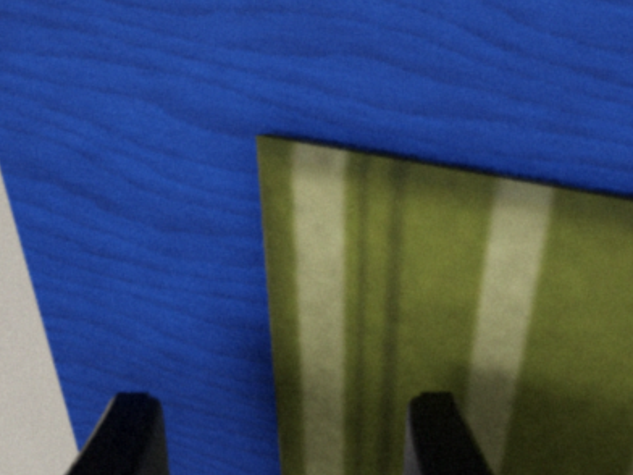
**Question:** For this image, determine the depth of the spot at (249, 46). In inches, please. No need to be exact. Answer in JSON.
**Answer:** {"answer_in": 5}

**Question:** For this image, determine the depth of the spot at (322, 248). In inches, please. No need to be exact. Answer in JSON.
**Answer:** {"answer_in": 6}

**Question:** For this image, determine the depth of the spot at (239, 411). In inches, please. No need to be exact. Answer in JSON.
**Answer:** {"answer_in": 8}

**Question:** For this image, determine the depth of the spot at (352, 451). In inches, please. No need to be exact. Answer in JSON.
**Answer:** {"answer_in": 7}

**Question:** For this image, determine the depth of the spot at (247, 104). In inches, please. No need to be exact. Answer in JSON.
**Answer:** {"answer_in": 5}

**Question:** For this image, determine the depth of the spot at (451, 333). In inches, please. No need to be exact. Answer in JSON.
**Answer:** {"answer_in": 6}

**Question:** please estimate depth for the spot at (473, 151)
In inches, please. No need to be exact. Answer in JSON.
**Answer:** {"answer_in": 5}

